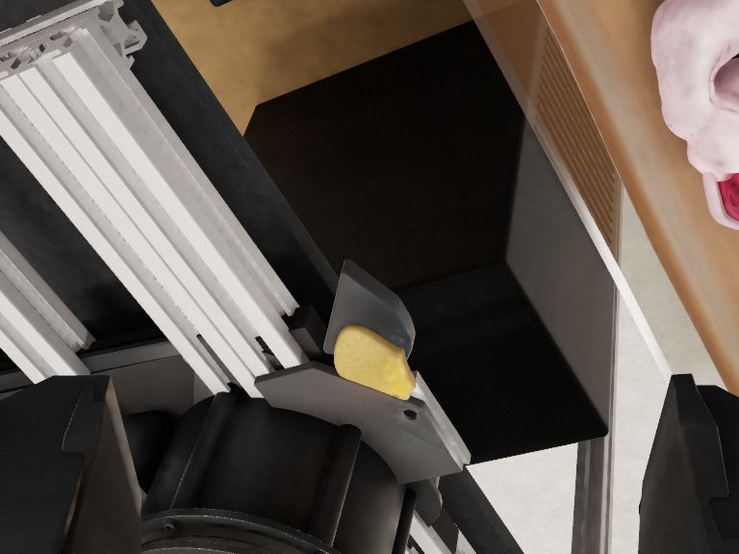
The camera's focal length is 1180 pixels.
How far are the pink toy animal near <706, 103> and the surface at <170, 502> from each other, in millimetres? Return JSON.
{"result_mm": 220}
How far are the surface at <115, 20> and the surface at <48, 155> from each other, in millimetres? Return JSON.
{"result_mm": 47}
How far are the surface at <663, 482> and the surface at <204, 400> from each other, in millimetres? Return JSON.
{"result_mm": 336}
